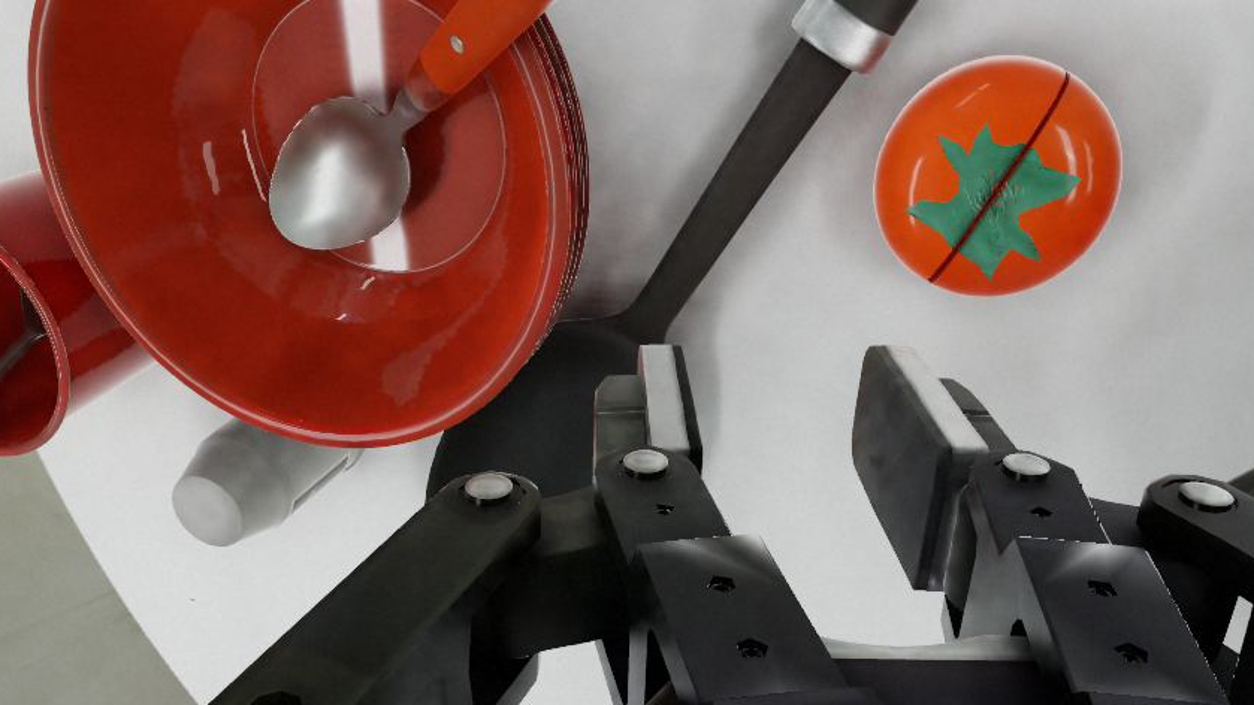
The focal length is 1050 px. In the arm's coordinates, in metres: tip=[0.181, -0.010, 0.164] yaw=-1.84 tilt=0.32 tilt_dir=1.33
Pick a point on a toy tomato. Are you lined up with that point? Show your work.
Toy tomato: pixel (1039, 227)
Spot straight below the gripper: (857, 167)
Offset right in the picture ≈ 0.048 m
Offset up in the picture ≈ 0.000 m
Picture right, in the arm's axes = (cos(yaw), sin(yaw)) = (cos(-1.84), sin(-1.84)) = (-0.266, -0.964)
Picture up, in the arm's axes = (-sin(yaw), cos(yaw)) = (0.964, -0.266)
Move = offset right × picture right + offset up × picture up = 0.048 × (-0.266, -0.964) + 0.000 × (0.964, -0.266) = (-0.013, -0.046) m
New position = tip + move = (0.181, -0.010) + (-0.013, -0.046) = (0.168, -0.056) m
Distance to move = √((-0.013)² + (-0.046)²) = 0.048 m
Lined up (within 0.02 m)? 0.048 ≥ 0.02, so no
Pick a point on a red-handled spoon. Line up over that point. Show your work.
Red-handled spoon: pixel (325, 174)
Spot straight below the gripper: (857, 167)
Offset right in the picture ≈ -0.162 m
Offset up in the picture ≈ -0.010 m
Picture right, in the arm's axes = (cos(yaw), sin(yaw)) = (cos(-1.84), sin(-1.84)) = (-0.266, -0.964)
Picture up, in the arm's axes = (-sin(yaw), cos(yaw)) = (0.964, -0.266)
Move = offset right × picture right + offset up × picture up = -0.162 × (-0.266, -0.964) + (-0.010) × (0.964, -0.266) = (0.033, 0.159) m
New position = tip + move = (0.181, -0.010) + (0.033, 0.159) = (0.214, 0.149) m
Distance to move = √(0.033² + 0.159²) = 0.162 m
Lined up before moving (within 0.02 m)? 0.162 ≥ 0.02, so no
